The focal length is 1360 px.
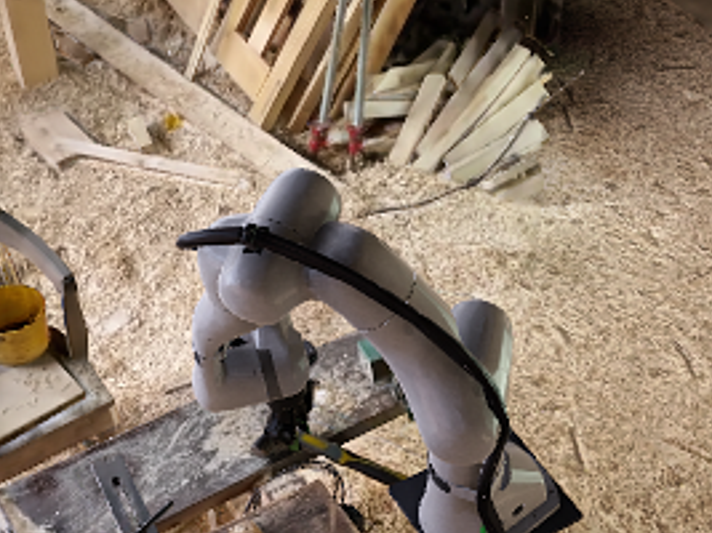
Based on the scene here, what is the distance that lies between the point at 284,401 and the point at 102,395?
2.078 feet

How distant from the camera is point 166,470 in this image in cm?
236.1

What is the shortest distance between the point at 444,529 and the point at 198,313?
499 millimetres

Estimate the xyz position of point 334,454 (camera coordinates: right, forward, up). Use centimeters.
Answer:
(-3.7, 234.9, -32.7)

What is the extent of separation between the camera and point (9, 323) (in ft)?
9.46

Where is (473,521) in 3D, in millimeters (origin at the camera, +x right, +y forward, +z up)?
(176, 2020, -383)

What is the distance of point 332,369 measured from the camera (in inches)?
98.66

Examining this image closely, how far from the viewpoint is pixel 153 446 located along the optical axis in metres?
2.40

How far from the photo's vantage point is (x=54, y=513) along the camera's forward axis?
90.89 inches

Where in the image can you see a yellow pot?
[14, 313]

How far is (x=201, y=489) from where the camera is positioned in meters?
2.33

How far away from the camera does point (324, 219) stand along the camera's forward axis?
177.4 cm

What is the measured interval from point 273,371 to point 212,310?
0.666 ft

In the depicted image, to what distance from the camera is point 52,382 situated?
2.76 meters

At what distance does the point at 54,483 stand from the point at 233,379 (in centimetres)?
47.2
